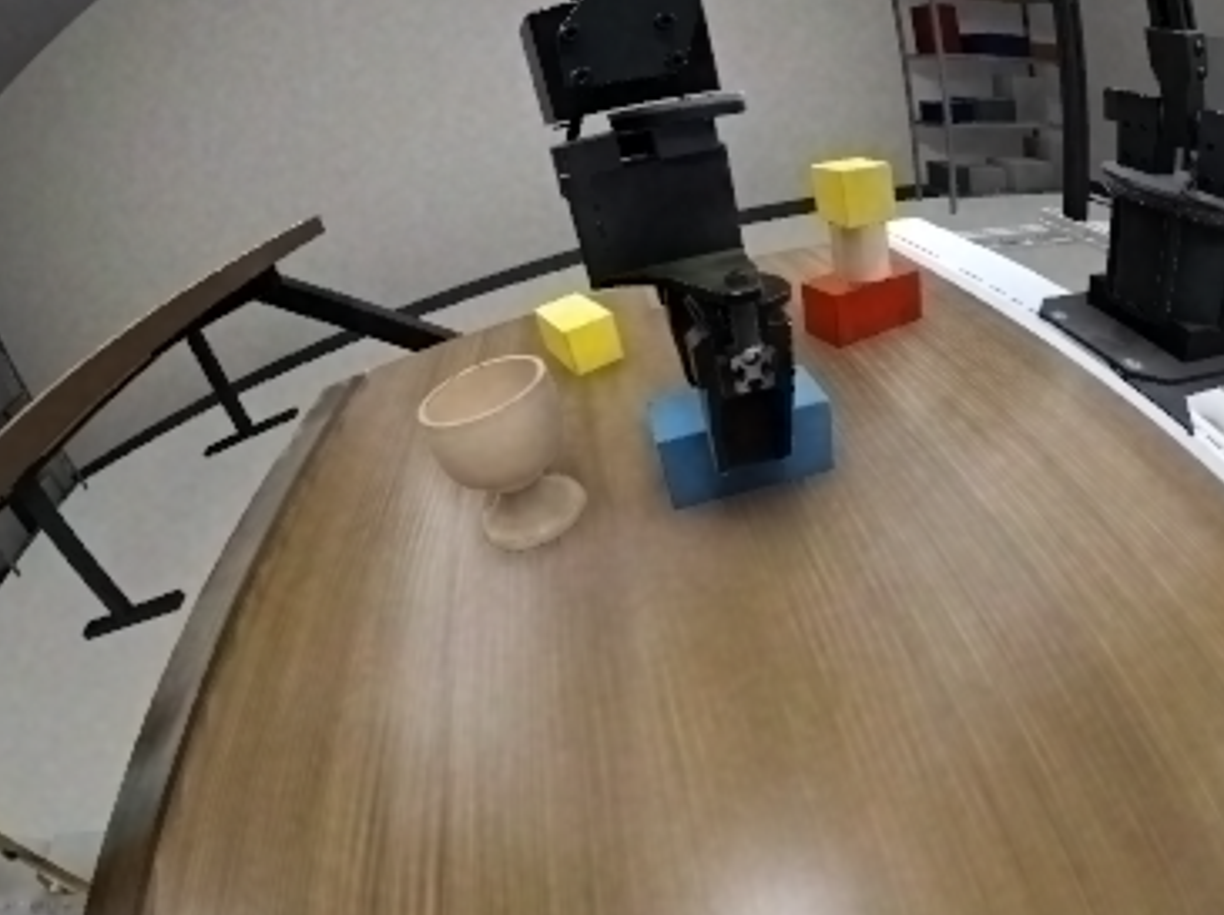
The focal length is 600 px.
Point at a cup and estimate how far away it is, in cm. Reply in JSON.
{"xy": [501, 434], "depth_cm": 18.5}
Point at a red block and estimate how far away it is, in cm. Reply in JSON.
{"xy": [856, 316], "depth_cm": 27.6}
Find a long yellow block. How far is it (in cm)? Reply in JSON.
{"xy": [595, 346], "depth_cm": 31.6}
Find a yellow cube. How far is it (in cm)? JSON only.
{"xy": [840, 196], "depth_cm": 24.1}
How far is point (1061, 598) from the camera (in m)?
0.147
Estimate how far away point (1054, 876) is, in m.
0.094
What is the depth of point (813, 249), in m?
0.415
